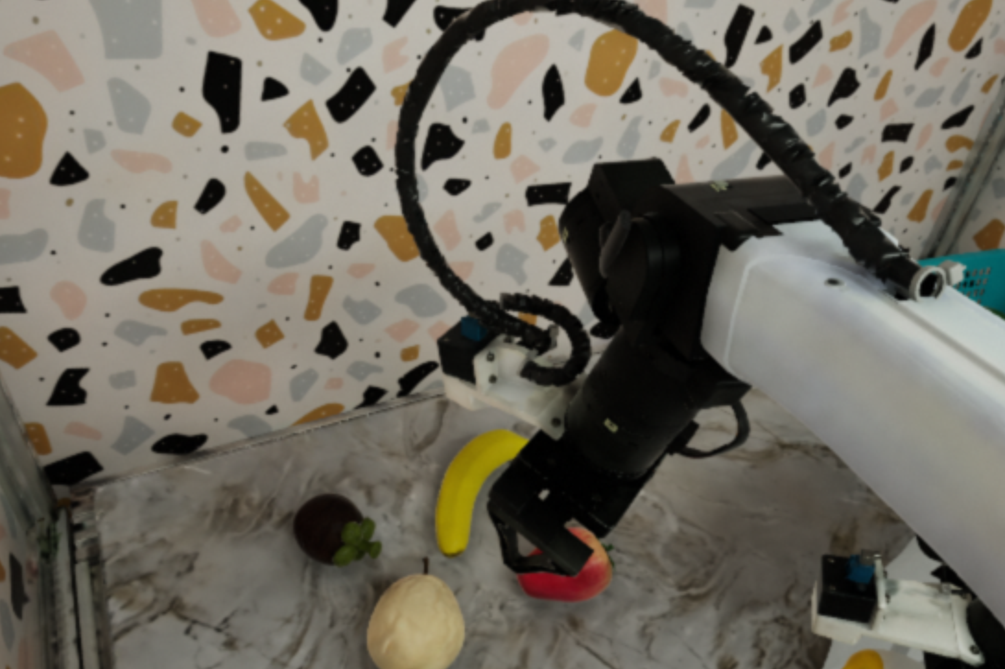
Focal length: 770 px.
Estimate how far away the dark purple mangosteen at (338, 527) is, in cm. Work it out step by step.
Actual span ≈ 6.3 cm
Endpoints: (295, 539), (371, 519)
Apparent span = √((371 − 295)² + (539 − 519)²) = 79 px
Distance = focal length × actual span ÷ apparent span = 770 × 6.3 ÷ 79 = 61.4 cm
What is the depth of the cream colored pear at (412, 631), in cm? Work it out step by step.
Actual span ≈ 7.3 cm
Endpoints: (374, 663), (454, 597)
Apparent span = √((454 − 374)² + (663 − 597)²) = 104 px
Distance = focal length × actual span ÷ apparent span = 770 × 7.3 ÷ 104 = 54.0 cm
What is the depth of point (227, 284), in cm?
66.6
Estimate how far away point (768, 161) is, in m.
0.887
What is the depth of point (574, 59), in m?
0.694
